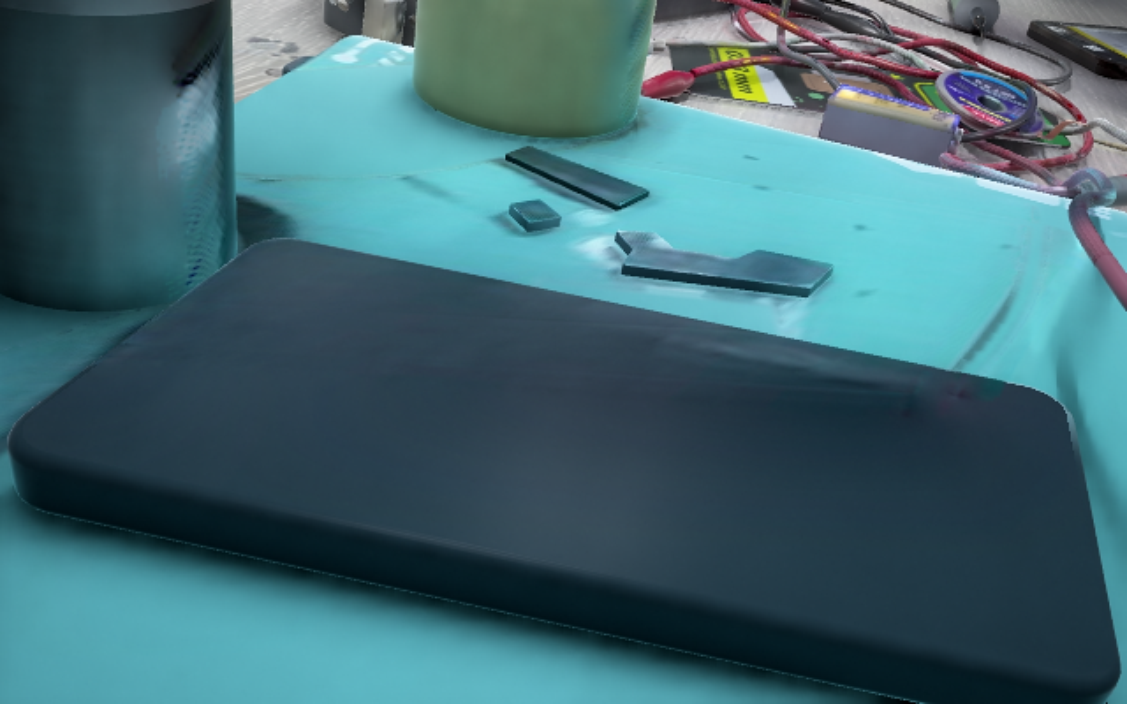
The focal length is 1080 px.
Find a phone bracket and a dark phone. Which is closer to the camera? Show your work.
Phone bracket: pixel (652, 259), depth ~ 23.2 cm
Dark phone: pixel (624, 409), depth ~ 16.8 cm
Depths: 16.8 < 23.2
Closer to the camera: dark phone
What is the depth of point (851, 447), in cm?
16.8
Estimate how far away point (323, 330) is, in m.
0.175
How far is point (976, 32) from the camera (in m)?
0.559
